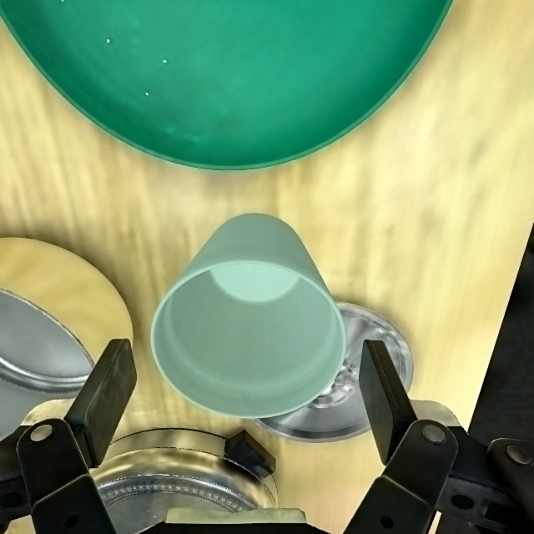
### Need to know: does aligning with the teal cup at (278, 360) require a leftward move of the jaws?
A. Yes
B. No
B. No

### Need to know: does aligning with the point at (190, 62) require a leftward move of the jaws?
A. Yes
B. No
A. Yes

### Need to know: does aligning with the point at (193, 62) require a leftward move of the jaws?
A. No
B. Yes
B. Yes

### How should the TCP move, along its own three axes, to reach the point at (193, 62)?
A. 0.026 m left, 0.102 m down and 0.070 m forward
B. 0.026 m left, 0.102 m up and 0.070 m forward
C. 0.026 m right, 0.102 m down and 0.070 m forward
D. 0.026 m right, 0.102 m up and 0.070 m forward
B. 0.026 m left, 0.102 m up and 0.070 m forward

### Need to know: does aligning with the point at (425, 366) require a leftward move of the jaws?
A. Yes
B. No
B. No

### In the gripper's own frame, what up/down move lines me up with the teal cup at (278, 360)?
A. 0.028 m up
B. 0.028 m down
B. 0.028 m down

